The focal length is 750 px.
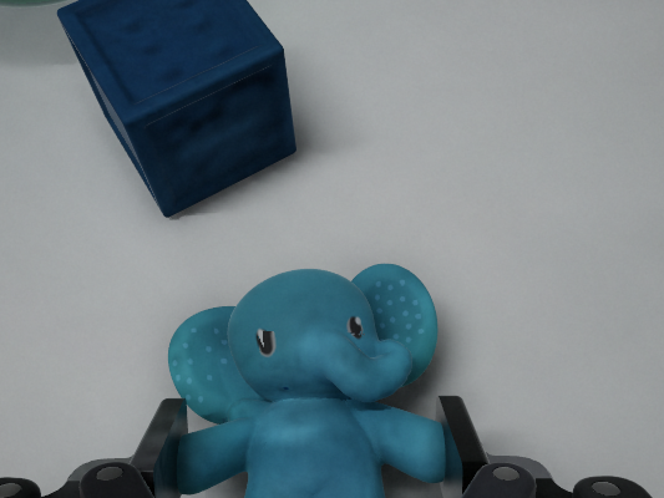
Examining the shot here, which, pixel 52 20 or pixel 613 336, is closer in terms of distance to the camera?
pixel 613 336

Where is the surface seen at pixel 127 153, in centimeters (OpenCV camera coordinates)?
(-7.4, -3.4, 27.1)

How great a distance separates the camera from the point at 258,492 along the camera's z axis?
184 mm

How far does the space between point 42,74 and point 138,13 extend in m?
0.080

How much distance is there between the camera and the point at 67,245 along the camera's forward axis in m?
0.260

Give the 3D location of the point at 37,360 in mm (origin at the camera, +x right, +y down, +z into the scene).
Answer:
(-94, 36, 240)

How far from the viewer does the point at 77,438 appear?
0.227 metres

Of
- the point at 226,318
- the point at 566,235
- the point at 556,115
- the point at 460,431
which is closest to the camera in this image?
the point at 460,431

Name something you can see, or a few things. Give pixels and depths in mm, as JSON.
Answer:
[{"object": "dark blue block", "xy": [198, 108], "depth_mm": 230}]

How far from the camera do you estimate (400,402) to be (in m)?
0.230

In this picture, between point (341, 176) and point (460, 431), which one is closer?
point (460, 431)

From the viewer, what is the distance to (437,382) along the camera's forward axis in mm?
233

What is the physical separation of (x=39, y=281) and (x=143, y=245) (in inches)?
1.44

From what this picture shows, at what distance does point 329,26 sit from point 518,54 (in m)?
0.076

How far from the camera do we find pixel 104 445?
0.742 ft

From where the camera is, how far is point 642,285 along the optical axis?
24.6 cm

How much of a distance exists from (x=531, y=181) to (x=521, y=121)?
27 millimetres

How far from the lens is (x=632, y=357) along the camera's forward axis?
235mm
